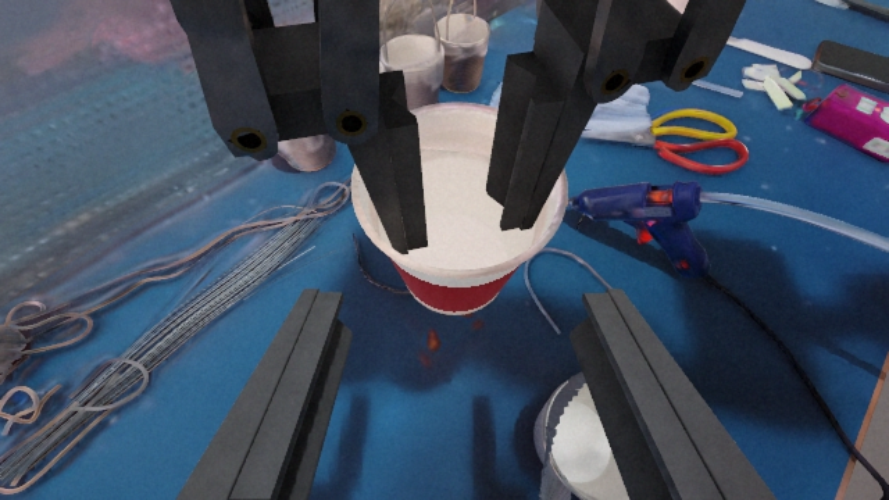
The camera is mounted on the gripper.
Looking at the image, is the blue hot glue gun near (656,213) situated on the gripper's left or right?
Right
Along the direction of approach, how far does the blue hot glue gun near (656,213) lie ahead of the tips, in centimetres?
15.8 centimetres
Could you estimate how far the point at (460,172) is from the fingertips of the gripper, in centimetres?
6.3 centimetres
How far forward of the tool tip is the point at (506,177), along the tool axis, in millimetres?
23 millimetres
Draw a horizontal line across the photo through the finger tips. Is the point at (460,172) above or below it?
Above
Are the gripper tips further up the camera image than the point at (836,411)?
Yes
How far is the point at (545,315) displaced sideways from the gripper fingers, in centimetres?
8.4 centimetres to the right
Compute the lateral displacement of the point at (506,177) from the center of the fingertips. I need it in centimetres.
1.6 centimetres to the right
